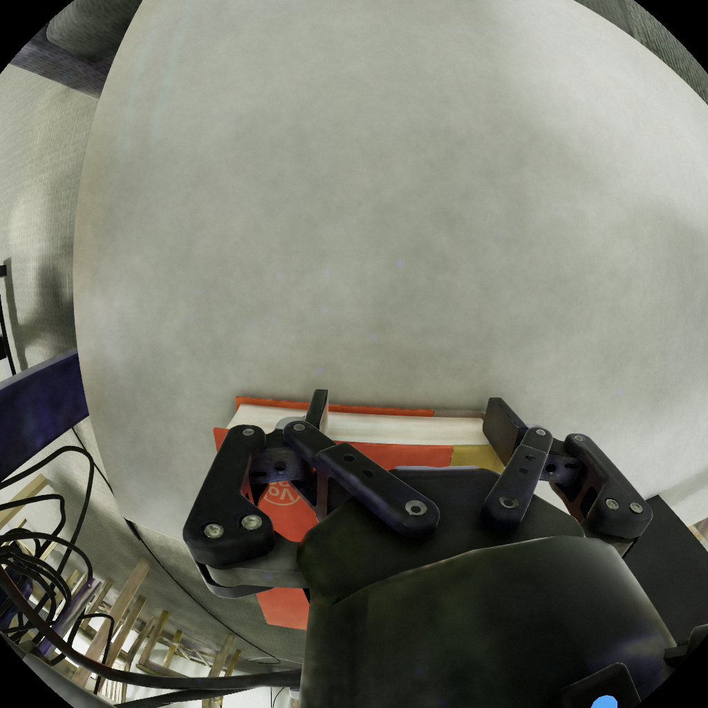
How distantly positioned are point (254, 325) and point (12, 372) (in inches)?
50.43

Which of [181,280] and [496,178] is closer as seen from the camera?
[496,178]

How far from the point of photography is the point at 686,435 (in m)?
0.191

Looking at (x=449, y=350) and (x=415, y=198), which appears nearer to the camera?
(x=415, y=198)

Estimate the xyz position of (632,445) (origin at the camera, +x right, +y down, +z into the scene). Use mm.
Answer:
(253, 83, 193)

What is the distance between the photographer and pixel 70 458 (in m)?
0.807

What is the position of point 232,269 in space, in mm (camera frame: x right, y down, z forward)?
(-69, -48, 163)

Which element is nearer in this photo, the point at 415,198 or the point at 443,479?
the point at 443,479

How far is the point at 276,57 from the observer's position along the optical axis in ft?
0.400

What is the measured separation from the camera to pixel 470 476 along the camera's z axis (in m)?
0.091

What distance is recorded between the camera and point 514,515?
65 mm

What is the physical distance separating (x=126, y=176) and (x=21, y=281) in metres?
1.097

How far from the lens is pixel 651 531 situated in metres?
0.175

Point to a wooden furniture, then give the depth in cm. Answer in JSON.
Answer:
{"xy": [218, 662], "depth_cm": 96.2}

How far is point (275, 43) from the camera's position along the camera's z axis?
0.387 feet

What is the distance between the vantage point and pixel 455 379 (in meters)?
0.179

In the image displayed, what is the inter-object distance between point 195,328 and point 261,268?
5.7 centimetres

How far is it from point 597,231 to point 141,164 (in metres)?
0.297
